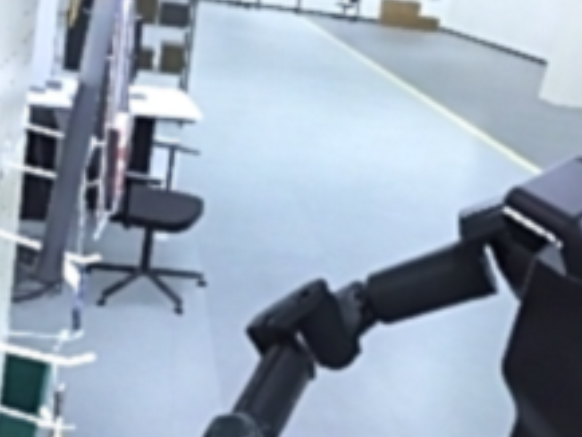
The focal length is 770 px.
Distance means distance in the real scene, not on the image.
The estimated distance from the spot at (575, 223) to the spot at (328, 325) is 17 in.
Measured in 3D, the distance from the spot at (535, 189) to the spot at (537, 323) is 7 in.
Of the spot at (328, 325) and the spot at (537, 323), the more remote from the camera is the spot at (328, 325).
The distance from the camera to the spot at (575, 223) is 31 in.
